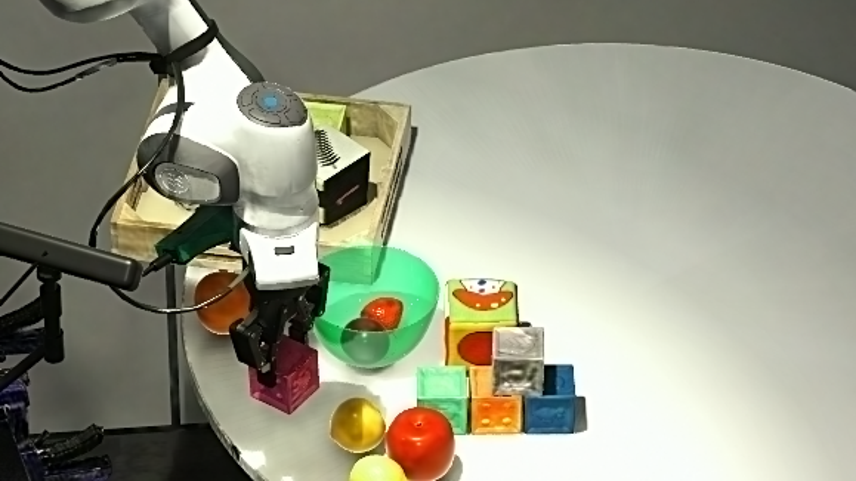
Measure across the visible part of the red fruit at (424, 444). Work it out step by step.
True size ≈ 7.3 cm
Edge pixels: (386, 444), (454, 444)
Size in the image = 454 - 386 = 68 px
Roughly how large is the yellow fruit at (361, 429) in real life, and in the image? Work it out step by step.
True size ≈ 6.0 cm
Edge pixels: (337, 405), (377, 445)
Size in the image = sqrt((377 - 337)^2 + (445 - 405)^2) = 57 px
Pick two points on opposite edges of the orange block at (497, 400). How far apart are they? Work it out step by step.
True size ≈ 5.7 cm
Edge pixels: (469, 400), (521, 400)
Size in the image = 521 - 469 = 52 px
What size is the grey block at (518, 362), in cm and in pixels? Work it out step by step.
True size ≈ 7.5 cm
Edge pixels: (518, 327), (518, 396)
Size in the image = 396 - 327 = 69 px
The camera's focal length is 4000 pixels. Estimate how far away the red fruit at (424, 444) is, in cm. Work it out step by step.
Depth = focal length * true size / size in the image = 4000 * 7.3 / 68 = 429.4 cm
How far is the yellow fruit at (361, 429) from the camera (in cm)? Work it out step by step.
Depth = focal length * true size / size in the image = 4000 * 6.0 / 57 = 421.1 cm
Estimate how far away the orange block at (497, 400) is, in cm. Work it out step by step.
Depth = focal length * true size / size in the image = 4000 * 5.7 / 52 = 438.5 cm
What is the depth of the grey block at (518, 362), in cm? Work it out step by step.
Depth = focal length * true size / size in the image = 4000 * 7.5 / 69 = 434.8 cm
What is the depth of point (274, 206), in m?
4.028
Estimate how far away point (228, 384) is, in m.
4.386
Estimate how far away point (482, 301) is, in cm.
438.6
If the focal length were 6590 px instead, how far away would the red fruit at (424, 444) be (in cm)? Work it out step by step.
Depth = focal length * true size / size in the image = 6590 * 7.3 / 68 = 707.5 cm
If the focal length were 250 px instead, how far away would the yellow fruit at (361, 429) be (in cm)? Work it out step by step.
Depth = focal length * true size / size in the image = 250 * 6.0 / 57 = 26.3 cm
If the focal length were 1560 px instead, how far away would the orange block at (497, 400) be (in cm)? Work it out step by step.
Depth = focal length * true size / size in the image = 1560 * 5.7 / 52 = 171.0 cm
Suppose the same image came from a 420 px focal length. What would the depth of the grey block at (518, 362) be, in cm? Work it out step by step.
Depth = focal length * true size / size in the image = 420 * 7.5 / 69 = 45.7 cm
